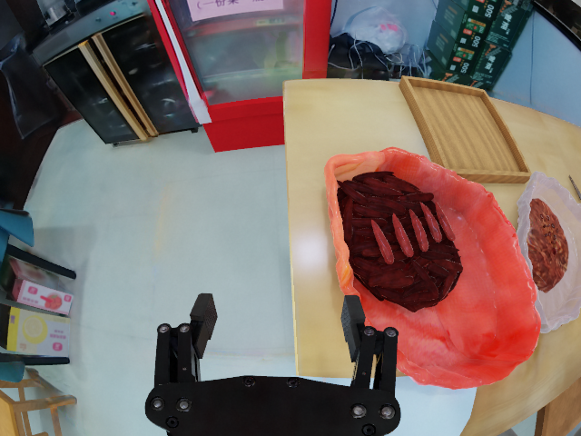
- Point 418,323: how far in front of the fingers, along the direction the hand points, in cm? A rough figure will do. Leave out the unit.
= 7
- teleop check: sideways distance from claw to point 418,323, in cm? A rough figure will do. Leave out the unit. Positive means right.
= 15
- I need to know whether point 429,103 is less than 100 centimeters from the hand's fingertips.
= Yep.
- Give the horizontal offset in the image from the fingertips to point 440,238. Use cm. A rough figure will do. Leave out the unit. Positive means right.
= 17
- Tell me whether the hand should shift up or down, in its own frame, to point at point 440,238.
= down
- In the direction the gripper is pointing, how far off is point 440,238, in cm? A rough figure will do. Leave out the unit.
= 12
